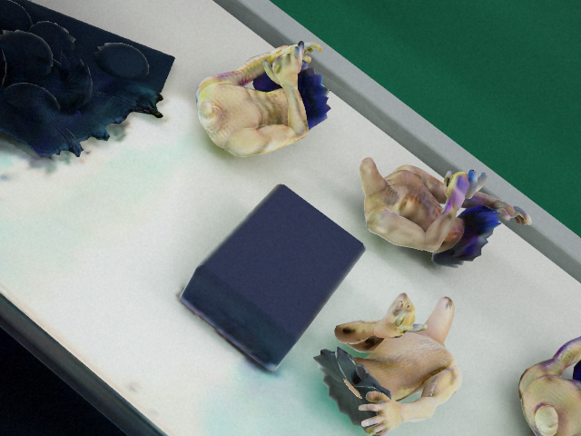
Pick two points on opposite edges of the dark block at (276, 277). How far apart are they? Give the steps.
Real span ≈ 7.4 cm
Edge pixels: (224, 238), (320, 310)
Span in the image = √((320 - 224)² + (310 - 238)²) = 120 px
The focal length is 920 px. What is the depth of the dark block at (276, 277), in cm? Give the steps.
Depth = focal length · real span / span in the image = 920 · 7.4 / 120 = 56.7 cm
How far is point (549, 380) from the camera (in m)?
0.61
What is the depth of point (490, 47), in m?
0.95
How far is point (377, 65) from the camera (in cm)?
83.8
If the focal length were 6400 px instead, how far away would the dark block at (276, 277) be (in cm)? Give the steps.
Depth = focal length · real span / span in the image = 6400 · 7.4 / 120 = 394.7 cm
